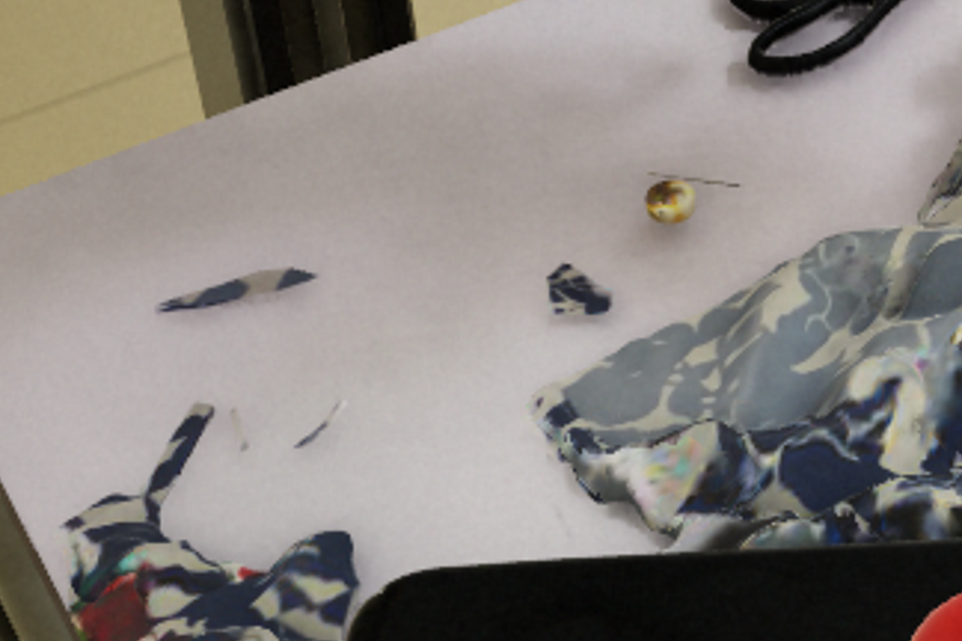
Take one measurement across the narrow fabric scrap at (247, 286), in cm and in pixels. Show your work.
Physical span ≈ 5.5 cm
Opposite edges: (155, 309), (305, 272)
Apparent span = √((305 − 155)² + (309 − 272)²) = 154 px
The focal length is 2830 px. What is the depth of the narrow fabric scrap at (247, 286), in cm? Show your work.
Distance = focal length × physical span ÷ apparent span = 2830 × 5.5 ÷ 154 = 101.1 cm
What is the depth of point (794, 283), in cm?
97.8
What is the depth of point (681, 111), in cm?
107.9
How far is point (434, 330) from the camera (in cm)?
99.4
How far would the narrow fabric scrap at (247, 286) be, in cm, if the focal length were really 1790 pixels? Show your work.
Distance = focal length × physical span ÷ apparent span = 1790 × 5.5 ÷ 154 = 63.9 cm
